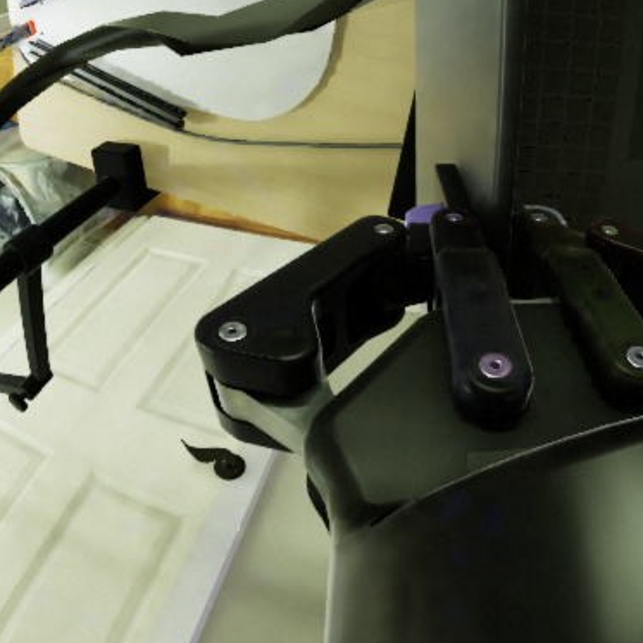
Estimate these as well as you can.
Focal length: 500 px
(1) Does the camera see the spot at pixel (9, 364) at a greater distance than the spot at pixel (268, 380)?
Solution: yes
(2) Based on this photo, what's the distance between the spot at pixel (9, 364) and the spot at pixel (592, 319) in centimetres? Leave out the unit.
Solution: 145.5
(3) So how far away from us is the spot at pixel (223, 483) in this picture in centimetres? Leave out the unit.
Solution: 100.0
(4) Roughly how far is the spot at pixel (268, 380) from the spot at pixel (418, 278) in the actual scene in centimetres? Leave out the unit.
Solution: 5.2
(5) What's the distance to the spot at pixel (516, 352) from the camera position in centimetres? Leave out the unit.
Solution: 7.6
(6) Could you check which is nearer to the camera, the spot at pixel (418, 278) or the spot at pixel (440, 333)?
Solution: spot at pixel (440, 333)
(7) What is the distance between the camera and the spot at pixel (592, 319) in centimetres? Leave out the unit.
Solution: 8.1
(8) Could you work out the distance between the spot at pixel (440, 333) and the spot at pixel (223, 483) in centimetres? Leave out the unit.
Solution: 99.4
